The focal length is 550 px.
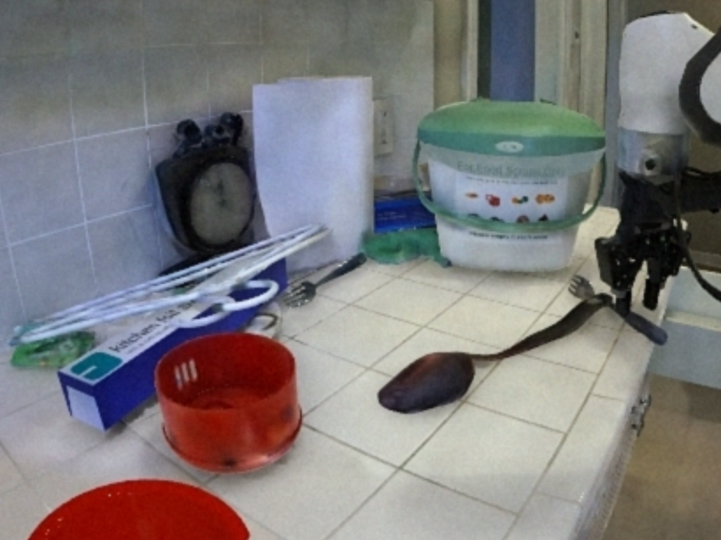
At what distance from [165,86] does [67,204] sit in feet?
0.702

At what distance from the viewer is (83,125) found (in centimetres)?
61.7

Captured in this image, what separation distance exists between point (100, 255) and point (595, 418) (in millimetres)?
626

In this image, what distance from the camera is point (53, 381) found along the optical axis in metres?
0.528

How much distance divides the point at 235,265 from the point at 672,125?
1.755 feet

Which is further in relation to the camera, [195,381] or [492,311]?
[492,311]

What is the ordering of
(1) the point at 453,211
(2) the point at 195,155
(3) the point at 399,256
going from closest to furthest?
(2) the point at 195,155
(1) the point at 453,211
(3) the point at 399,256

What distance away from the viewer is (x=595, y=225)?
1005 mm

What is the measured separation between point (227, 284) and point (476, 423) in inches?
11.01

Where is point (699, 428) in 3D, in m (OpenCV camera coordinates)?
(1.229, 0.611, 1.691)

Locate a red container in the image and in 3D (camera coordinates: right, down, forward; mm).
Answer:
(241,390), at (-112, 114, 501)

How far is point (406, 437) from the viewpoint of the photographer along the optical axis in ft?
1.511

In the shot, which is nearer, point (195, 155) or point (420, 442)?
point (420, 442)

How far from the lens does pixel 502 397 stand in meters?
0.509

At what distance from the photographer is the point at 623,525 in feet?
4.428

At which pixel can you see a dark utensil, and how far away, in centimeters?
(416,379), 50.4 centimeters

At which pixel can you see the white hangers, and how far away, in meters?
(267, 295), 0.498 meters

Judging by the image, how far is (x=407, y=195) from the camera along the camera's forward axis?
39.74 inches

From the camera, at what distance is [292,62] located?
2.893ft

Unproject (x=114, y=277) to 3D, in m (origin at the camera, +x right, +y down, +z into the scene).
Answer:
(-0.340, 0.016, 0.708)
